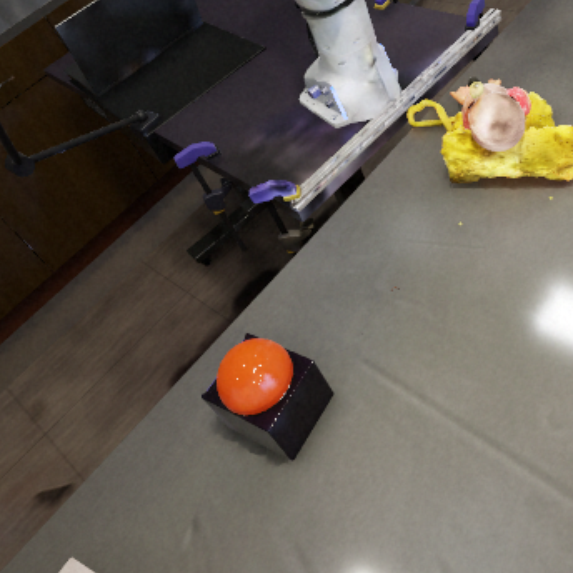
Seen from the camera, of the black box @ <254, 390> and point <125, 432> the further one is point <125, 432>.
The z-distance from the camera to point <547, 318> is 31 in.
Of point <292, 7> and point <537, 520>, the more distant from the viewpoint is point <292, 7>.
Between point <292, 269> and point <293, 472>, the one lying at greater depth is point <292, 269>.
The z-distance from the camera to point <490, 174> is 36 in.
Straight-line distance, the black box @ <254, 390> to point <125, 432>: 58 in.
